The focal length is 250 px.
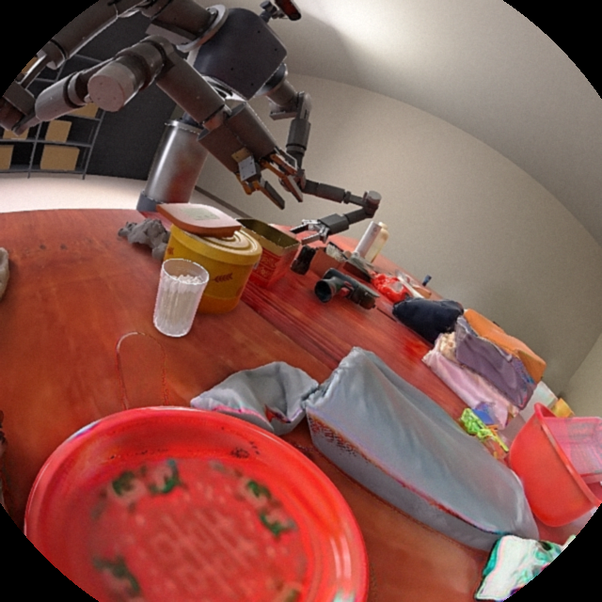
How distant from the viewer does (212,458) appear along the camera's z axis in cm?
16.4

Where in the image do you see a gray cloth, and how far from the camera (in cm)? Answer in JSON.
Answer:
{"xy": [149, 235], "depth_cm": 37.4}

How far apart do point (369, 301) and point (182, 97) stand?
60.5 cm

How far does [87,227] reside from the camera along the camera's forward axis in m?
0.342

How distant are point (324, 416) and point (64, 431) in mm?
234

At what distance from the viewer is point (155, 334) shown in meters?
0.251

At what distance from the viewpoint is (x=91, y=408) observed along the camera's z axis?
0.460 feet

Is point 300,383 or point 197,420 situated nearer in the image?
point 197,420

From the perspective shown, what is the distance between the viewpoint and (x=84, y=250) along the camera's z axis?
0.942 feet

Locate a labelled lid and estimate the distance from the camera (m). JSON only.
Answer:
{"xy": [207, 226], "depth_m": 0.286}

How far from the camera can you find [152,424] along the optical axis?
0.486 ft

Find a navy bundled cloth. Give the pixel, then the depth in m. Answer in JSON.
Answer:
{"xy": [427, 319], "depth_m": 0.739}

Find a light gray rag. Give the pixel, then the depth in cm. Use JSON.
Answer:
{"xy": [271, 393], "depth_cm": 25.1}

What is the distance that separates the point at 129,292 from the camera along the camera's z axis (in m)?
0.281

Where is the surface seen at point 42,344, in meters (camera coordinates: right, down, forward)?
(-0.249, 0.042, 0.145)

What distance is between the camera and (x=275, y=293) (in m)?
0.501

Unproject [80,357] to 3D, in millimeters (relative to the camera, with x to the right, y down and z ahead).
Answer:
(-209, 54, 167)

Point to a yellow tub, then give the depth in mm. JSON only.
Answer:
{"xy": [240, 242], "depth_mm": 345}

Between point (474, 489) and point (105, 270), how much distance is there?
1.886ft

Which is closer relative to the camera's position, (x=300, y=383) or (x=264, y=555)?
(x=264, y=555)

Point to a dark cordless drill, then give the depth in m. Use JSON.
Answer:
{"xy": [325, 290], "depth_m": 0.624}

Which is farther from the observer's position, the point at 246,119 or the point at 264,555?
the point at 246,119

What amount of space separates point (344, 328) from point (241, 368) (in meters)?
0.286
